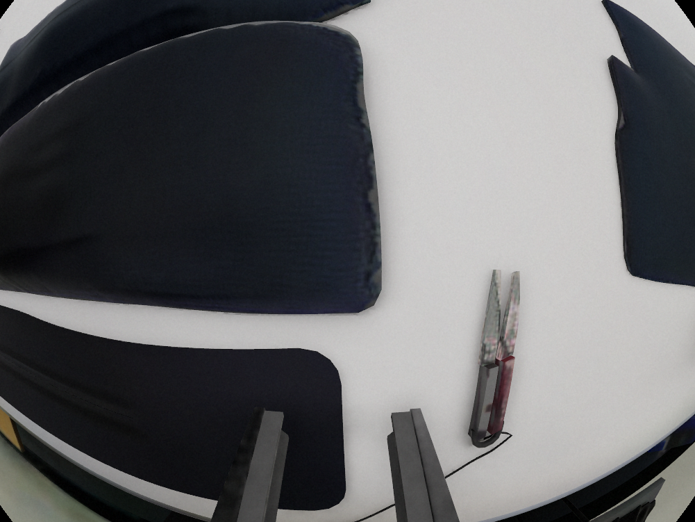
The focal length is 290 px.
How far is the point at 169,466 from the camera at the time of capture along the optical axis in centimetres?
13.0

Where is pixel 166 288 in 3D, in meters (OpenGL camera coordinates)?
(-0.083, -0.012, -0.116)

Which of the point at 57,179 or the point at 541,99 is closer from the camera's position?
the point at 57,179

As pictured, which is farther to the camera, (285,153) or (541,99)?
(541,99)

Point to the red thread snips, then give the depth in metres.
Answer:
[486,392], 0.125 metres

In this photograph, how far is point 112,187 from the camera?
10.2 centimetres

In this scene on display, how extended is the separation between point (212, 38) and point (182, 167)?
7.5 cm

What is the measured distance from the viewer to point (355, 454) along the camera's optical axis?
13.4 cm

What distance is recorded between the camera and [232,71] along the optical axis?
4.50 inches

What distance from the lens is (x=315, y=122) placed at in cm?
11.8

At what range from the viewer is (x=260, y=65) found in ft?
0.380

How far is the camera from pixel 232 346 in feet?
0.443

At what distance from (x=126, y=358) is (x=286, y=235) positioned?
12.9cm

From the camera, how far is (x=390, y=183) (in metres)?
0.137

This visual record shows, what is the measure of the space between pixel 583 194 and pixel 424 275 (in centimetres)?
12.2

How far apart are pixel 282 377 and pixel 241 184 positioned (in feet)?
0.304

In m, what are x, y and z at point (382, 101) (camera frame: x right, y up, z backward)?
(0.019, 0.085, -0.138)
